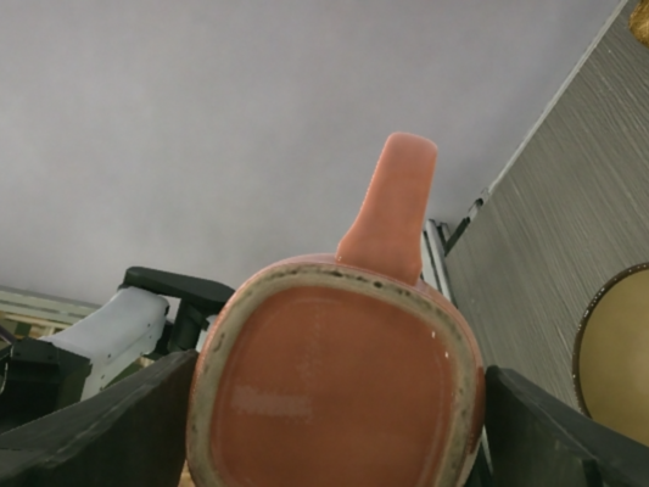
camera-to-point 331,241 distance (centimeters) = 81
farther from viewpoint point 370,163 vs point 303,303 = point 370,163
point 341,177 z-depth (centimeters) = 74
direct distance point 194,236–point 34,362 (centimeters) = 36
farther object (point 147,452 | point 194,236) = point 194,236
